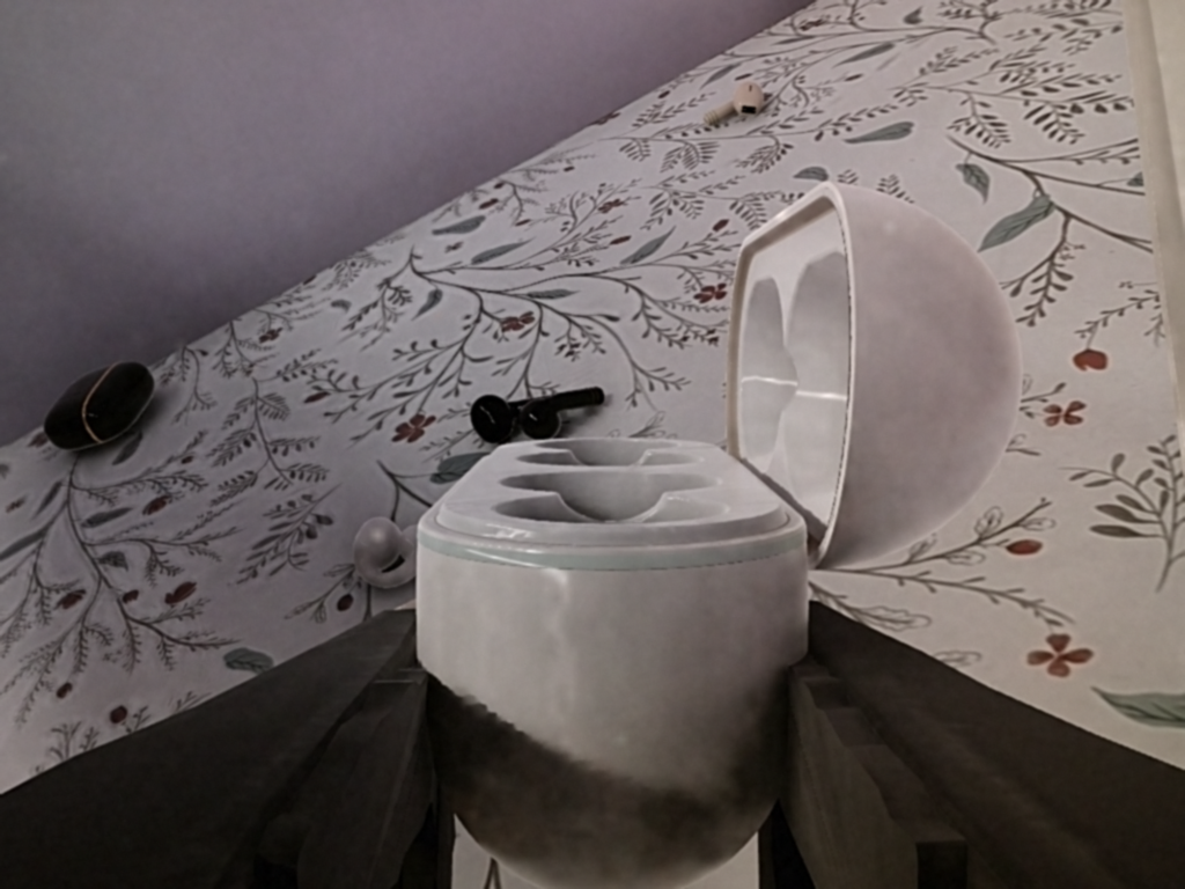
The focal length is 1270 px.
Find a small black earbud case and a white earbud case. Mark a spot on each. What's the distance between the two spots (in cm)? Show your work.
Small black earbud case: at (98, 410), depth ~ 58.1 cm
White earbud case: at (865, 404), depth ~ 6.6 cm
Difference in the image plane ~ 24.1 cm
Depth difference = 58.1 - 6.6 = 51.5 cm
Total distance = sqrt(difference in the image plane**2 + depth difference**2) = sqrt(24.1**2 + 51.5**2) = 56.9 cm
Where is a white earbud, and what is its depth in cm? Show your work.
Location: (369, 548)
Edges: (385, 517), (385, 587)
Size in pixels = 587 - 517 = 70 px
Physical size ~ 2.3 cm
Distance from the camera = focal length * physical size / size in pixels = 1270 * 2.3 / 70 = 41.7 cm
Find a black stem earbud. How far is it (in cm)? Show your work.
Location: (542, 427)
Edges: (523, 432), (587, 387)
Size in pixels = sqrt((587 - 523)**2 + (432 - 387)**2) = 78 px
Physical size ~ 2.8 cm
Distance from the camera = focal length * physical size / size in pixels = 1270 * 2.8 / 78 = 45.6 cm
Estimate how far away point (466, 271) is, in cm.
61.0
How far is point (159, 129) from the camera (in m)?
0.707
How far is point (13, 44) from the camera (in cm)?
66.3
